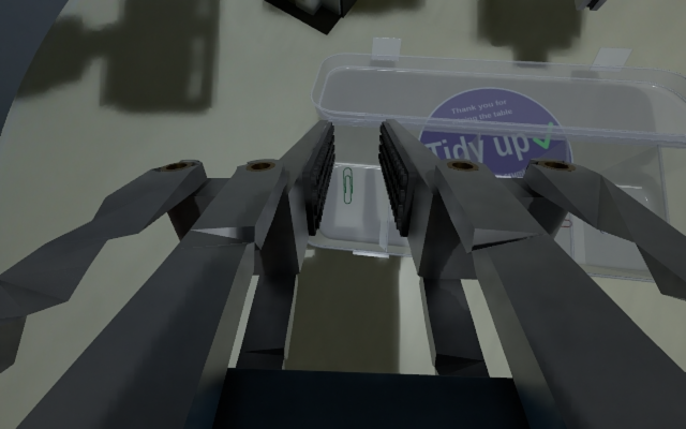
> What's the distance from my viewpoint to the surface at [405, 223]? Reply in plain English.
In this image, the depth of the surface at [405, 223] is roughly 69 millimeters.
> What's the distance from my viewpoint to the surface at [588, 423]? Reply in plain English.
In this image, the depth of the surface at [588, 423] is roughly 14 millimeters.
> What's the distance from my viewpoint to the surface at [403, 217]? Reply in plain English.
In this image, the depth of the surface at [403, 217] is roughly 68 millimeters.
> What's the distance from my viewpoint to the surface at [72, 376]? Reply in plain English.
In this image, the depth of the surface at [72, 376] is roughly 16 millimeters.
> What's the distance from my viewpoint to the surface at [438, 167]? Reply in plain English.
In this image, the depth of the surface at [438, 167] is roughly 49 millimeters.
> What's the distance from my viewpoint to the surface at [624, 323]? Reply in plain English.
In this image, the depth of the surface at [624, 323] is roughly 19 millimeters.
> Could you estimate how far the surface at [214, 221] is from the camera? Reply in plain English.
Measured from the camera, the surface at [214, 221] is 33 millimeters away.
